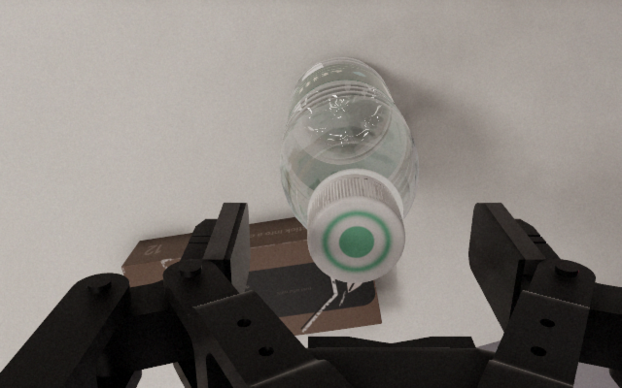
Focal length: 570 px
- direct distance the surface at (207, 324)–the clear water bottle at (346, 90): 0.158 m
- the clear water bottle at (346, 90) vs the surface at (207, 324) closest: the surface at (207, 324)
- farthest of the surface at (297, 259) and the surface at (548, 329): the surface at (297, 259)
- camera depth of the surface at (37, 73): 0.333 m
